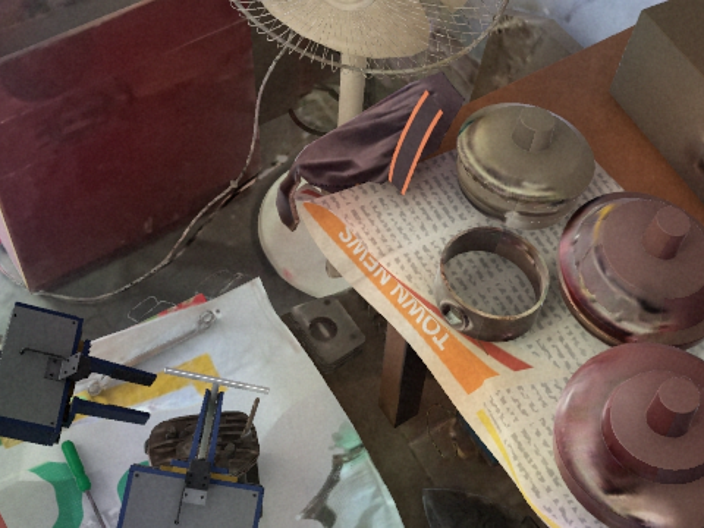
the spot at pixel (8, 276) or the maroon domed cylinder at (619, 291) nearer to camera
Answer:
The maroon domed cylinder at (619, 291)
the grey metal ring housing at (531, 267) or the grey metal block at (320, 316) nearer to camera
Answer:
The grey metal ring housing
the cream pedestal fan at (348, 19) or the dark purple-brown cloth at (338, 157) nearer to camera
Answer:
The dark purple-brown cloth
the olive-beige domed cylinder at (495, 175) or the spot at pixel (304, 31) nearer to camera
Answer:
The olive-beige domed cylinder at (495, 175)
